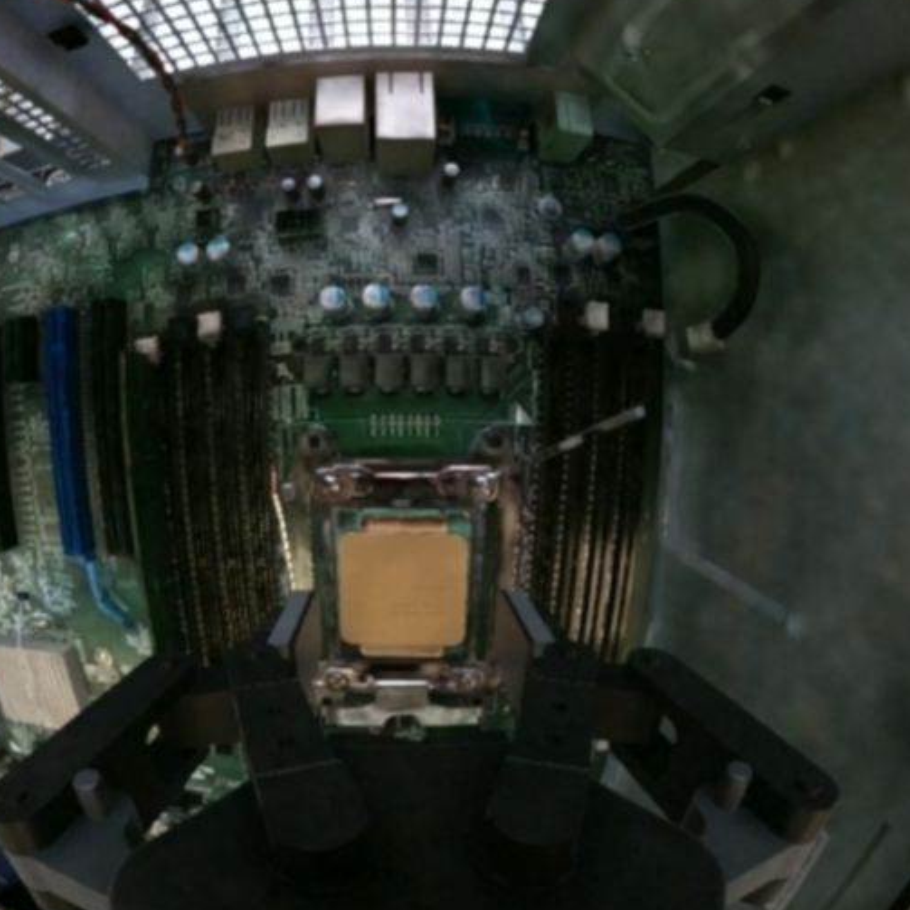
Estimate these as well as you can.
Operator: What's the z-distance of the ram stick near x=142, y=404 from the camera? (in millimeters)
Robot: 144
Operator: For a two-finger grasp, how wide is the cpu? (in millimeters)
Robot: 44
